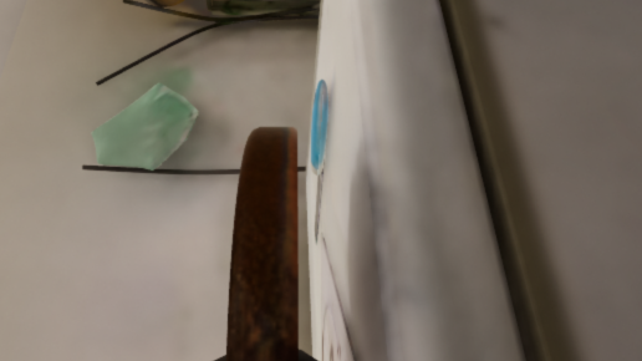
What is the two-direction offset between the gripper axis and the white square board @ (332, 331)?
4.0 centimetres to the right; 5.5 centimetres down

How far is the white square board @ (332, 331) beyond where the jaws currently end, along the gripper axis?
19.2 centimetres

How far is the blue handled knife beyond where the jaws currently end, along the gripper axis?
24.5 centimetres

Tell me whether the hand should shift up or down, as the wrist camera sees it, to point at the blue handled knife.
up

